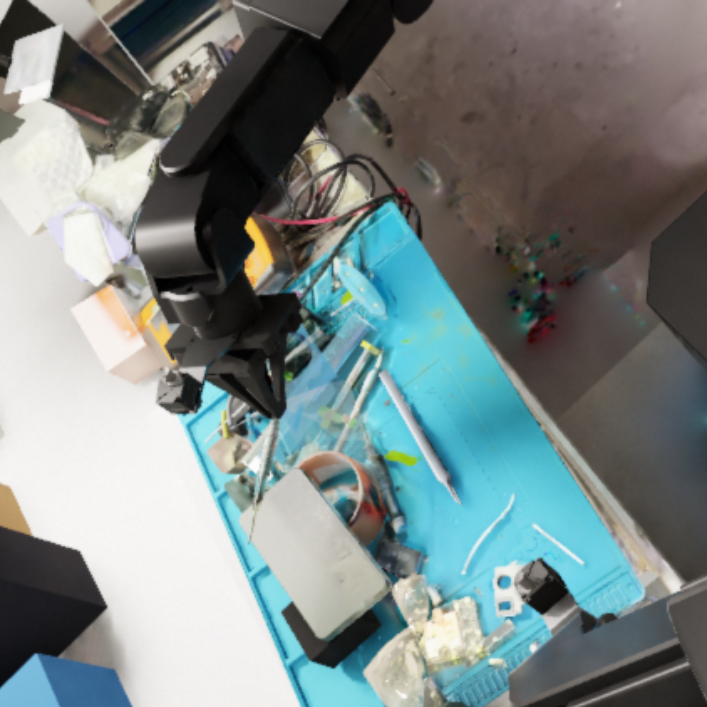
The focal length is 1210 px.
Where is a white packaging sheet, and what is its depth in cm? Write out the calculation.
Location: (20, 171)
Opposite edges: (3, 201), (76, 120)
Span in pixels = √((76 − 3)² + (201 − 120)²) = 109 px
Actual span ≈ 12.5 cm
Depth = focal length × actual span / span in pixels = 1210 × 12.5 / 109 = 138.8 cm
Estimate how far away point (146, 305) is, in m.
1.28
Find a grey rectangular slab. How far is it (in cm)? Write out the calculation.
Location: (320, 585)
Opposite edges: (278, 580), (349, 526)
Span in pixels = √((349 − 278)² + (580 − 526)²) = 89 px
Actual span ≈ 7.9 cm
Depth = focal length × actual span / span in pixels = 1210 × 7.9 / 89 = 107.4 cm
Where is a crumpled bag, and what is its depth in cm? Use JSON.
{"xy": [402, 662], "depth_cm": 98.2}
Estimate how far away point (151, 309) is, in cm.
128.0
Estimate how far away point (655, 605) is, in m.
0.59
